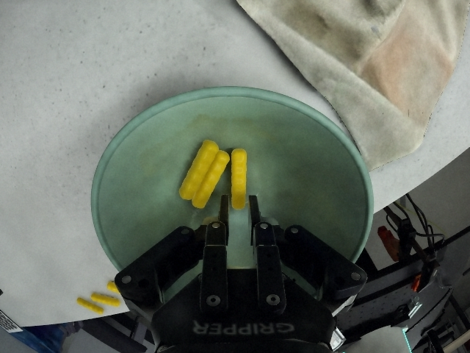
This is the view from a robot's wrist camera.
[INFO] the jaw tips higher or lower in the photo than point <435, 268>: higher
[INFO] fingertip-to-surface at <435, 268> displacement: right 33.0 cm / down 14.9 cm / forward 1.2 cm
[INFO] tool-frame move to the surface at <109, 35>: left 10.7 cm / up 14.2 cm / forward 2.7 cm
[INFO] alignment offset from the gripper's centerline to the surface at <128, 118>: left 9.4 cm / up 6.9 cm
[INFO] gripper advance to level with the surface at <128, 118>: 2.6 cm
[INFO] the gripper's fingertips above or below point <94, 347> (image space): above
